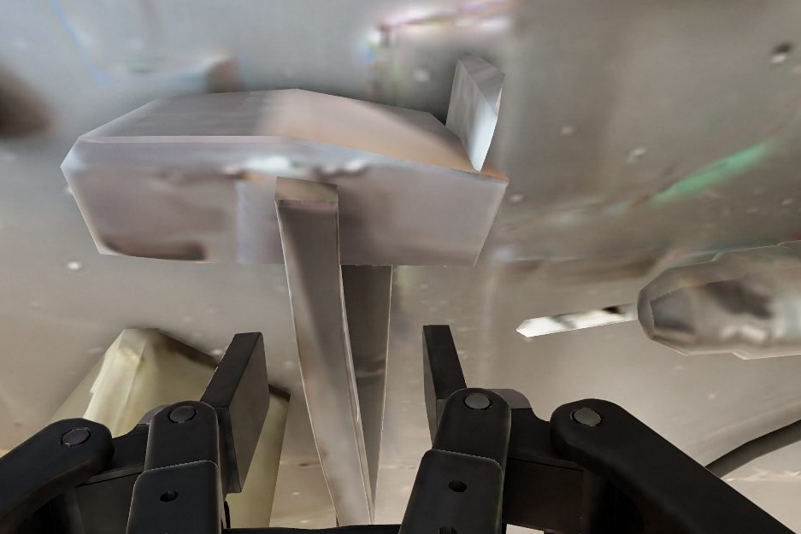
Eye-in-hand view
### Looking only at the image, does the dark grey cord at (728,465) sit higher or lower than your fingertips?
In the image, the dark grey cord at (728,465) appears lower than the fingertips.

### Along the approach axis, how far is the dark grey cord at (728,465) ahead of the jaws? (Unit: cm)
8.5cm ahead.

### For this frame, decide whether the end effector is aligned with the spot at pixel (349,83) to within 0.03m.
no

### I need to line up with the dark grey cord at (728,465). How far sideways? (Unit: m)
I'd say 0.161m right.

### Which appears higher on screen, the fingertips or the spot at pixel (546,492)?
In the picture, the fingertips appear higher than the spot at pixel (546,492).

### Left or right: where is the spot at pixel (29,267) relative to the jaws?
The answer is left.

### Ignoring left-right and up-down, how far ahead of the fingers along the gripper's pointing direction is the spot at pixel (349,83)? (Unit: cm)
The spot at pixel (349,83): 2.2cm.

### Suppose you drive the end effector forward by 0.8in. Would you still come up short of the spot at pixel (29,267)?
yes

